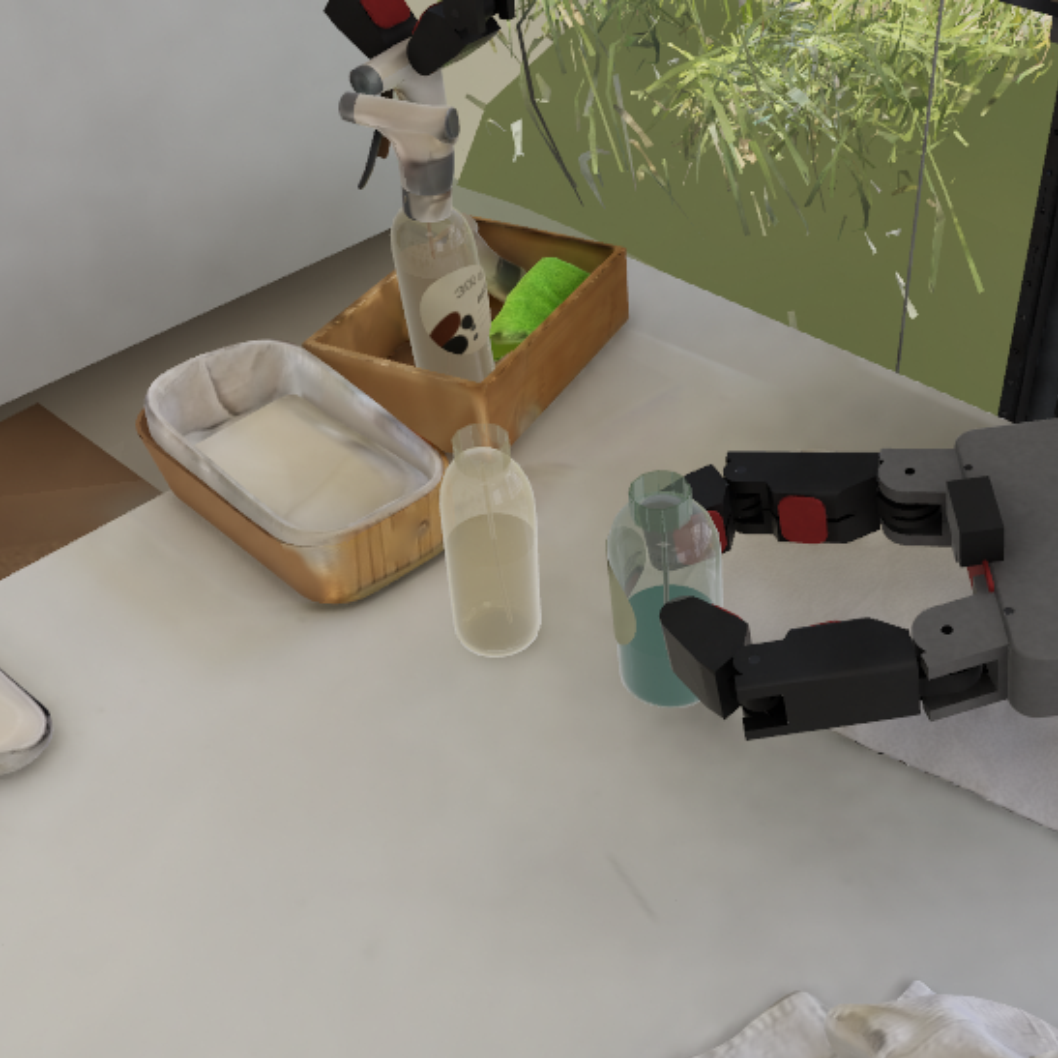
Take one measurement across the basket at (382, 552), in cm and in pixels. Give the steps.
Real size: about 13.8 cm
Edges: (237, 543), (359, 388)
Apparent size = sqrt((359 - 237)^2 + (543 - 388)^2) = 197 px
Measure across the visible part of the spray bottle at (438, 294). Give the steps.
Real size: about 6.2 cm
Edges: (402, 302), (487, 285)
Apparent size = sqrt((487 - 402)^2 + (302 - 285)^2) = 87 px
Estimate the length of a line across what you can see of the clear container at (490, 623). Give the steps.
Real size: about 5.4 cm
Edges: (444, 545), (537, 534)
Apparent size = sqrt((537 - 444)^2 + (545 - 534)^2) = 94 px
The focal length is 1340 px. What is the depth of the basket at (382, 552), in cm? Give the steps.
Distance = focal length * real size / apparent size = 1340 * 13.8 / 197 = 93.9 cm
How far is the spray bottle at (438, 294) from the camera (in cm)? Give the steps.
Distance = focal length * real size / apparent size = 1340 * 6.2 / 87 = 95.5 cm
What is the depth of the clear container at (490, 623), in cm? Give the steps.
Distance = focal length * real size / apparent size = 1340 * 5.4 / 94 = 77.0 cm
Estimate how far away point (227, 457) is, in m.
0.95
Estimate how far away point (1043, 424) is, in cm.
75.1
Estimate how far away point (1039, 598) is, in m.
0.66
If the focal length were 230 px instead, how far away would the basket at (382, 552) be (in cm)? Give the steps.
Distance = focal length * real size / apparent size = 230 * 13.8 / 197 = 16.1 cm
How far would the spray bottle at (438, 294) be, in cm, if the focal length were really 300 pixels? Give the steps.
Distance = focal length * real size / apparent size = 300 * 6.2 / 87 = 21.4 cm
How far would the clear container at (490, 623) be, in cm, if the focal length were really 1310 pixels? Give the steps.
Distance = focal length * real size / apparent size = 1310 * 5.4 / 94 = 75.3 cm
